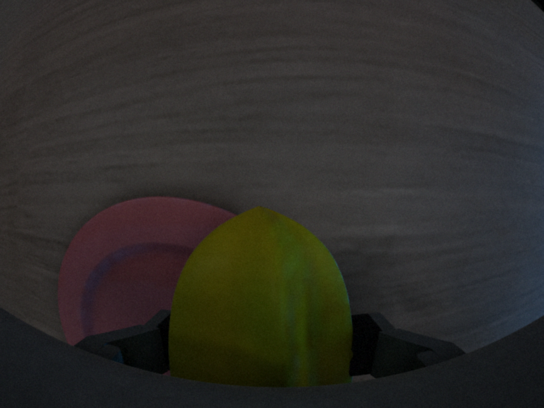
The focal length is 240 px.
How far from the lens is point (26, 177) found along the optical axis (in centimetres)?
15.9

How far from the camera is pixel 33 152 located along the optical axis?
158 mm

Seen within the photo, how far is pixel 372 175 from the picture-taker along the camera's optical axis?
0.154 m

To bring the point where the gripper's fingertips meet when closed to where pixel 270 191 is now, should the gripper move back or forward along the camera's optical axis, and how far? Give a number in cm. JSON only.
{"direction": "forward", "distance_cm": 7.1}

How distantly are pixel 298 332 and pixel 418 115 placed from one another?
17.3 centimetres

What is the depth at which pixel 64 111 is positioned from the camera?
6.16 inches

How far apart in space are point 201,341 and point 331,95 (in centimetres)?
15.9

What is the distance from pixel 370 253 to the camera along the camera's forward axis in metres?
0.155

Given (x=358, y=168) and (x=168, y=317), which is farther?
(x=358, y=168)

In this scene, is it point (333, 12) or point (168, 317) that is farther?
point (333, 12)

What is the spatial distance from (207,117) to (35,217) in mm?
203

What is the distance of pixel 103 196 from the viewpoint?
157 millimetres

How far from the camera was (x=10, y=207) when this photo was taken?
160 millimetres

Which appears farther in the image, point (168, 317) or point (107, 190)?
point (107, 190)

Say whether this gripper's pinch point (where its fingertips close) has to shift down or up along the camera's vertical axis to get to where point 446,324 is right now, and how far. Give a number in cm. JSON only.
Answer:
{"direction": "down", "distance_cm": 5.5}

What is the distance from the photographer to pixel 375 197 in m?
0.154

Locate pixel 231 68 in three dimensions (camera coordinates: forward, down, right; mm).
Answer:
(154, -96, -29)

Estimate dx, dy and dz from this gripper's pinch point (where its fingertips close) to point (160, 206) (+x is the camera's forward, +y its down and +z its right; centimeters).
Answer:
(5.8, -4.7, -6.9)

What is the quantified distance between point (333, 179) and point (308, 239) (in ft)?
0.319

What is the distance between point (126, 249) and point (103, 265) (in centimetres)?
3.0

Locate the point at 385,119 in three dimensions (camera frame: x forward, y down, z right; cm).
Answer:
(15.2, -6.0, 8.0)

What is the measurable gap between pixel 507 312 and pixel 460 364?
26.0 cm

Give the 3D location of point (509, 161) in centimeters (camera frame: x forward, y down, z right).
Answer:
(15.0, -4.0, 22.5)

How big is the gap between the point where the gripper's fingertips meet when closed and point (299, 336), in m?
0.037

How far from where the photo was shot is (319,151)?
0.154 metres
